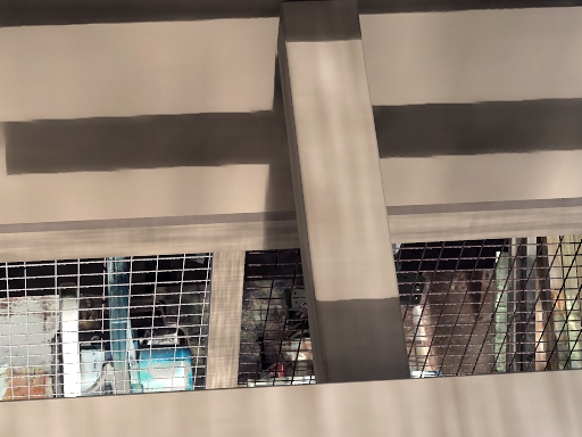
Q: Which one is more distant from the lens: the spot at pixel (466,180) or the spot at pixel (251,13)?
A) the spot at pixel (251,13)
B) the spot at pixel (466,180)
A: B
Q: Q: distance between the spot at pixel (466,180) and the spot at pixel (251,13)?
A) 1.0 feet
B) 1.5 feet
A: B
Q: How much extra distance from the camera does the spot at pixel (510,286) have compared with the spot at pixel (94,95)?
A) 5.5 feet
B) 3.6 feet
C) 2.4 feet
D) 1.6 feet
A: A
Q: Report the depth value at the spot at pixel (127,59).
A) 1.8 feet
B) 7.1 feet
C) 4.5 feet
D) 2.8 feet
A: B
